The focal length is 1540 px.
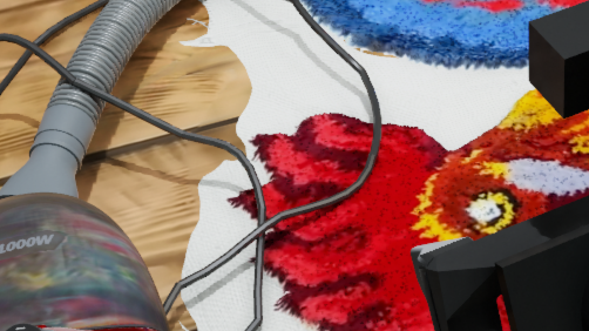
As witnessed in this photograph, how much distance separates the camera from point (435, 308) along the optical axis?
1.691 ft

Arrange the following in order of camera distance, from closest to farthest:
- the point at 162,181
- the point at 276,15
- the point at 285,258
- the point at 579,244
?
1. the point at 579,244
2. the point at 285,258
3. the point at 162,181
4. the point at 276,15

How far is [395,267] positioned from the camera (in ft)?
3.007

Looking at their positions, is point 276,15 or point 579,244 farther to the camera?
point 276,15

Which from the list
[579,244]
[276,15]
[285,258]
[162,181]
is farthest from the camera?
[276,15]

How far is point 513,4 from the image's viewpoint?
109.0cm

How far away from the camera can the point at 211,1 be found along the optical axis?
1.118 metres

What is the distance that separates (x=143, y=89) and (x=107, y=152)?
0.199 feet

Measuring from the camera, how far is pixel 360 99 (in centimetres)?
104.0

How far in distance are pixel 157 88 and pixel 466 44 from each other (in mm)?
216

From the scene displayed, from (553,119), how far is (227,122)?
0.218 m

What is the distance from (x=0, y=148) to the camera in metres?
1.034

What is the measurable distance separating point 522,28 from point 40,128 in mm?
344

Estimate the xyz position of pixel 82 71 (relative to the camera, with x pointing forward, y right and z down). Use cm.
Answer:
(99.1, -13.6, -6.1)

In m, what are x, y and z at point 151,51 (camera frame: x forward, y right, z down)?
(1.089, -0.101, -0.081)

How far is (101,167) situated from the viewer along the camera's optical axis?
1.017 meters

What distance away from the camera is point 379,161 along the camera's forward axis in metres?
0.983

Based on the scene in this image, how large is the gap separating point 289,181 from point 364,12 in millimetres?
173

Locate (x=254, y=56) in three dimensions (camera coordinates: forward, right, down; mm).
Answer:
(1079, -28, -76)

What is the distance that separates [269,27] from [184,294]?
240mm

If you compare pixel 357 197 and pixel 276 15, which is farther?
pixel 276 15

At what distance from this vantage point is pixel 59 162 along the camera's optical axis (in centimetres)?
94.4
